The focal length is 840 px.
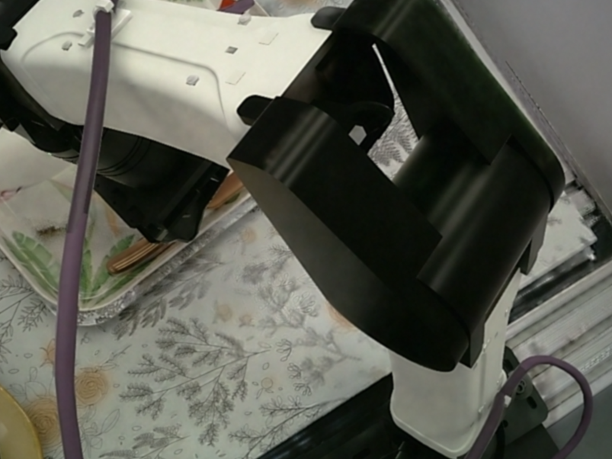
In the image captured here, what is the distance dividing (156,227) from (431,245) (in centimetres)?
31.4

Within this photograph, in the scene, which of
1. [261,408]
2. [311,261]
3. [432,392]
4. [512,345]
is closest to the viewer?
[311,261]

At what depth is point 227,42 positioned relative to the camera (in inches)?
12.69

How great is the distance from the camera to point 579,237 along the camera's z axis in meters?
0.75

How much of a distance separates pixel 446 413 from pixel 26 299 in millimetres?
364

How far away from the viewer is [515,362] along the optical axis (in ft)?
2.28

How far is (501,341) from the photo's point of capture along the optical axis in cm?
41.7

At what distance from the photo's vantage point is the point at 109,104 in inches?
14.84

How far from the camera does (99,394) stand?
0.65m

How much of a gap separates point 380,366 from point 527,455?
139mm

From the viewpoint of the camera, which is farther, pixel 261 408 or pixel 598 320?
pixel 598 320

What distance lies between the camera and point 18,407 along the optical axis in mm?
614

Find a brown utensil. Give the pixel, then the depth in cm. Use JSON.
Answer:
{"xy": [126, 258], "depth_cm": 67.2}

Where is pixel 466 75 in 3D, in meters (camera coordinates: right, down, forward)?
(0.058, -0.056, 0.303)

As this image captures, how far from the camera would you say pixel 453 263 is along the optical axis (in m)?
0.30

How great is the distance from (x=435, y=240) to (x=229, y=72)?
98 mm

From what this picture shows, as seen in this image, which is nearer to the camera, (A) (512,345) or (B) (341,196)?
(B) (341,196)

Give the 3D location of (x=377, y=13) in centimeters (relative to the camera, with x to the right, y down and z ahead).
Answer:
(2.5, -7.5, 29.2)
